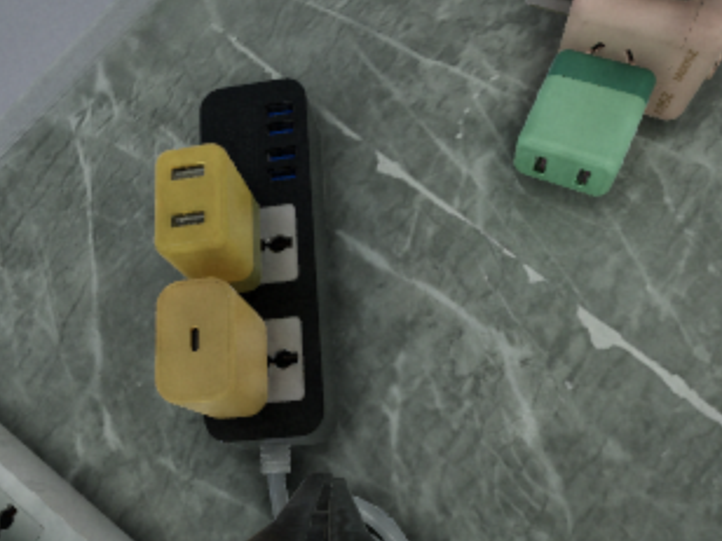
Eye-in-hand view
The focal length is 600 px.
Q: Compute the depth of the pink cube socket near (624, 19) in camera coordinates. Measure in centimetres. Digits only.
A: 24.4
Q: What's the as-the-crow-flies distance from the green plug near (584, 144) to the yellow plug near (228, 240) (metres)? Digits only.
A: 0.143
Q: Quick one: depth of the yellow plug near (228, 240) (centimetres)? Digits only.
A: 20.9
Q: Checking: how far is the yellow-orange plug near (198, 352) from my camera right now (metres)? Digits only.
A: 0.195
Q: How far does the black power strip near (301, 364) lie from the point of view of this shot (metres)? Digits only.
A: 0.232
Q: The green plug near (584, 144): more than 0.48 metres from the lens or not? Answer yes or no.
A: No.
